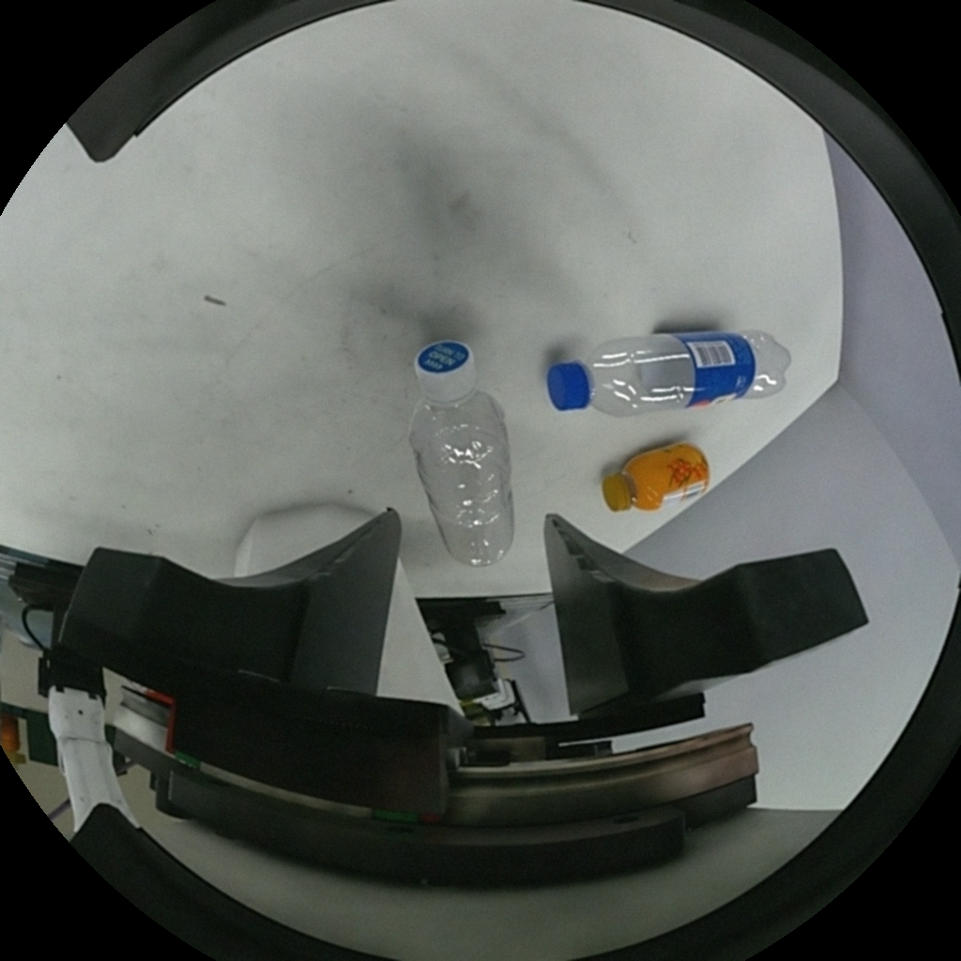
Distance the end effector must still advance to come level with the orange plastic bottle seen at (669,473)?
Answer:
14.7 cm
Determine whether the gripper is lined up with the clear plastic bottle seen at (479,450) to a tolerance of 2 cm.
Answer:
no
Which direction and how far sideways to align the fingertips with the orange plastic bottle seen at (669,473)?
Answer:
right: 20.0 cm
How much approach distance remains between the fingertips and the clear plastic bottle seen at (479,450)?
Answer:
6.1 cm
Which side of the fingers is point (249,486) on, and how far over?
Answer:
left: 17.1 cm
